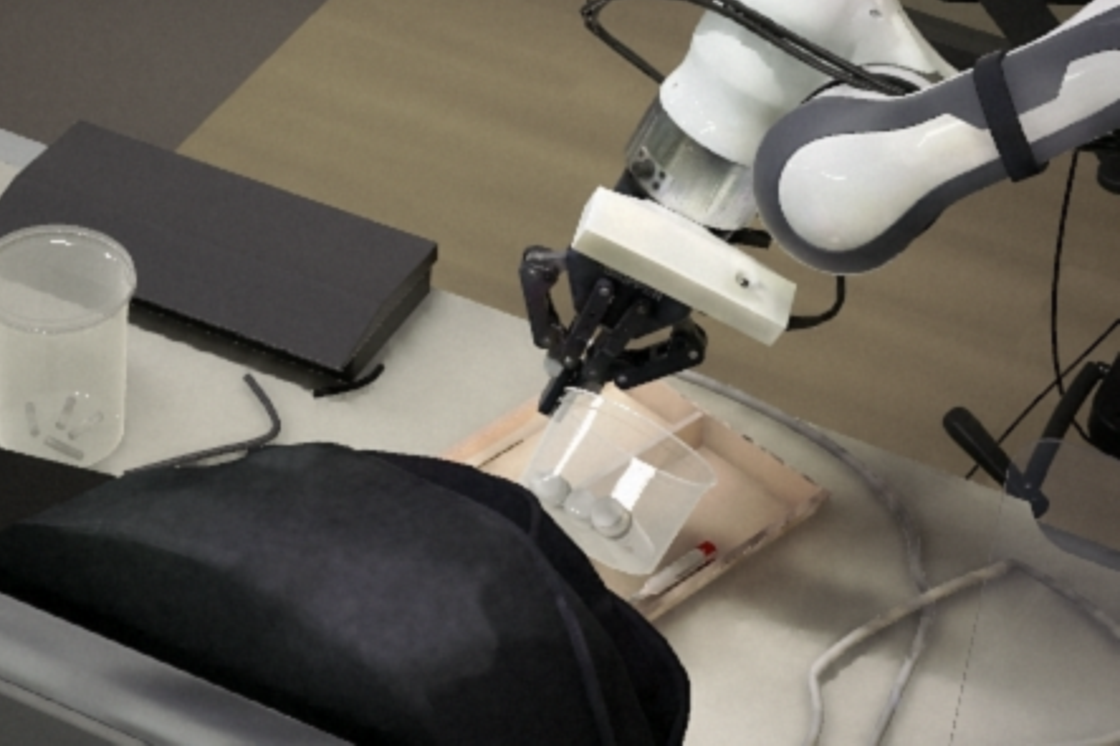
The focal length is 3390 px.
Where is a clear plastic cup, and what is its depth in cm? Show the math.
Pixel: (638, 476)
Edge pixels: (543, 431), (679, 530)
Span in the image = sqrt((679 - 543)**2 + (530 - 431)**2) = 168 px
Actual span ~ 10.4 cm
Depth = focal length * actual span / span in the image = 3390 * 10.4 / 168 = 209.9 cm
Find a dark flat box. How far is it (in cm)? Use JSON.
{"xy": [329, 307], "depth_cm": 236.9}
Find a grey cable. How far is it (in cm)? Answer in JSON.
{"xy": [916, 542], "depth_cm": 224.7}
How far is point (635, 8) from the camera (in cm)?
406.8
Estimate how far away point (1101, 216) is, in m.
3.755
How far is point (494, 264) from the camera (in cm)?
366.9
